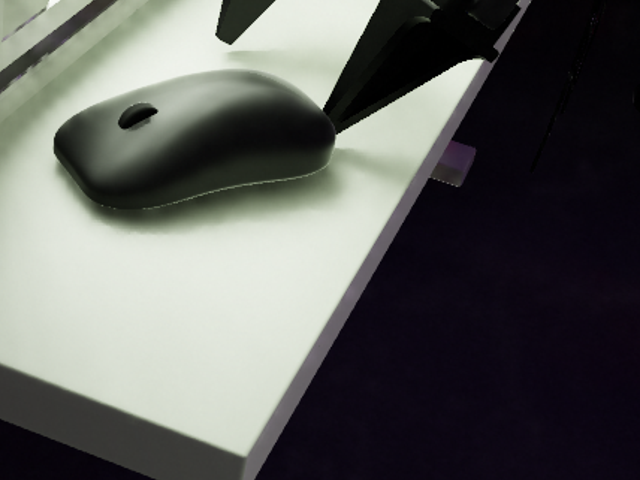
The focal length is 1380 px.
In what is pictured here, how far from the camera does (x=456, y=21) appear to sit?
1.871 feet

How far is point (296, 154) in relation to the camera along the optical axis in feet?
1.875

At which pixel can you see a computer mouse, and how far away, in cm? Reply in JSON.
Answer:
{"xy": [156, 147], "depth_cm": 54.6}

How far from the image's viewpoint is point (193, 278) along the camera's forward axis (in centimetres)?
52.2

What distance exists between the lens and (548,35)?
256.0 cm

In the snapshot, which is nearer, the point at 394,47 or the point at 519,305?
the point at 394,47

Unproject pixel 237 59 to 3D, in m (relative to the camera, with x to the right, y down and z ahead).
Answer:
(-0.040, -0.088, 0.671)

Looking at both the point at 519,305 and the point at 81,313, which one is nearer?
the point at 81,313

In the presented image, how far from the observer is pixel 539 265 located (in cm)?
192.7

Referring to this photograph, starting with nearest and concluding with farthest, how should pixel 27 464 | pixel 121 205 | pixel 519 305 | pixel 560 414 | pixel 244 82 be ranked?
pixel 121 205 → pixel 244 82 → pixel 27 464 → pixel 560 414 → pixel 519 305

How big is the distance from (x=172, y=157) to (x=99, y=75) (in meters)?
0.109

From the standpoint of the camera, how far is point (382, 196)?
0.592m

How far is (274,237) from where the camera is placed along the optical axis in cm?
55.3

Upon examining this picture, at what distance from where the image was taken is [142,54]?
659mm

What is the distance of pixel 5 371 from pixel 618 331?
1458mm

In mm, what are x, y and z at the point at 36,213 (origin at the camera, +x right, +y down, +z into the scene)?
(-110, -10, 539)

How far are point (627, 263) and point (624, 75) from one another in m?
0.612

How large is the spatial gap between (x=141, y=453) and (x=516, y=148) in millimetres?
1778
